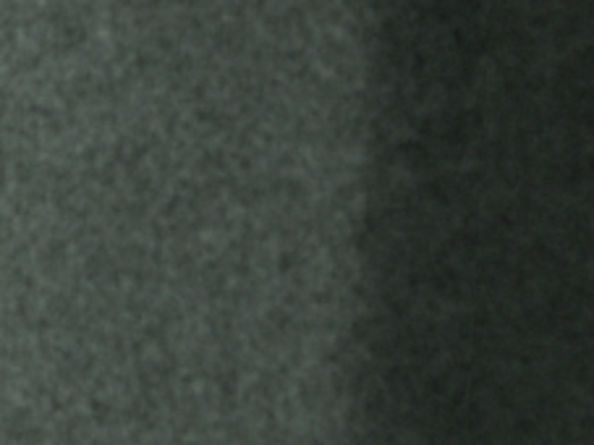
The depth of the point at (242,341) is 0.85 meters.
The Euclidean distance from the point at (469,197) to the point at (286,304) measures 0.12 meters.
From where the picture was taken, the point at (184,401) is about 0.86 meters away.
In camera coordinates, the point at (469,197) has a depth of 0.81 meters.
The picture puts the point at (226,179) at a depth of 0.85 meters.
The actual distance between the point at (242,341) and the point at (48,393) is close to 0.12 meters.
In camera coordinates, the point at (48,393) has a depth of 0.88 meters.
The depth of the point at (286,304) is 0.84 meters.
